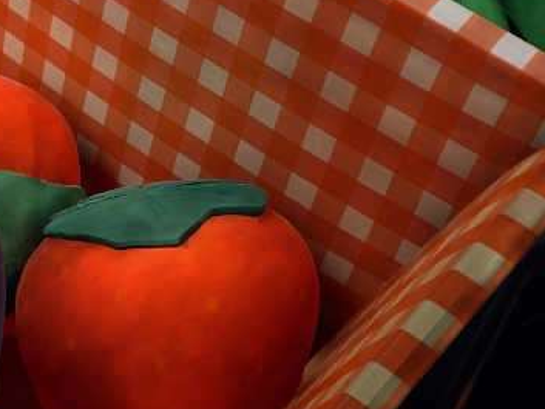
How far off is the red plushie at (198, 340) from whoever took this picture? around 18.1 centimeters
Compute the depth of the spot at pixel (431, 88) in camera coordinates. around 18.2 centimeters
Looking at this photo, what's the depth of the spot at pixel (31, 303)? around 19.3 centimeters
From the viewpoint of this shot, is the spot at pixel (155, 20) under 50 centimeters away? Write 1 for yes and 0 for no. 1
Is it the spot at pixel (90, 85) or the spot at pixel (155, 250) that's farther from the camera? the spot at pixel (90, 85)
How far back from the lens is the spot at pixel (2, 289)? around 16.9 centimeters
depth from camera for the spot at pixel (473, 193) around 18.6 centimeters
